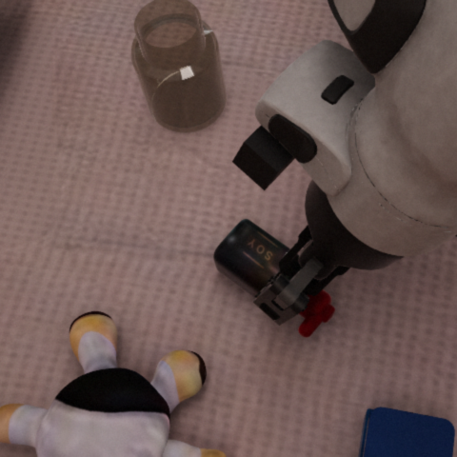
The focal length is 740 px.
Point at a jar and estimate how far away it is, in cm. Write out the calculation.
Pixel: (169, 29)
Edges: (135, 73), (220, 58)
Size in the image = √((220 - 135)² + (73 - 58)²) = 86 px
Real size ≈ 7.4 cm
Depth = focal length · real size / size in the image = 740 · 7.4 / 86 = 63.7 cm
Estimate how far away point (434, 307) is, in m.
0.608
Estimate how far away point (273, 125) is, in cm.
39.7
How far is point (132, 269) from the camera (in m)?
0.631
